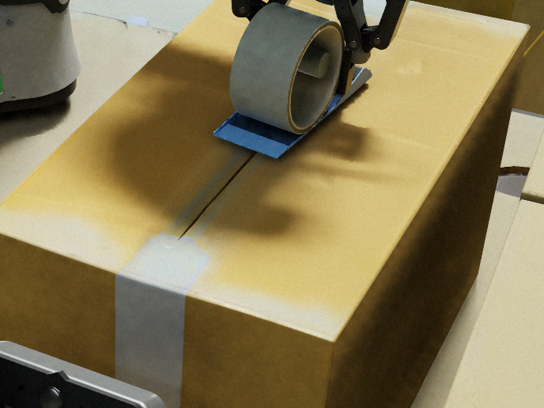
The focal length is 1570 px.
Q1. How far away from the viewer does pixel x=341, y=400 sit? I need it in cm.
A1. Roughly 104.4 centimeters

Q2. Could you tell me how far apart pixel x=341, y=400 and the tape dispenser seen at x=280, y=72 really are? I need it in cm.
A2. Roughly 23.8 centimeters

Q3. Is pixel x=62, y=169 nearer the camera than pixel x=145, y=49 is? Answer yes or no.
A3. Yes

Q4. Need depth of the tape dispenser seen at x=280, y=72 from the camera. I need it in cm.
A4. Roughly 111.2 centimeters

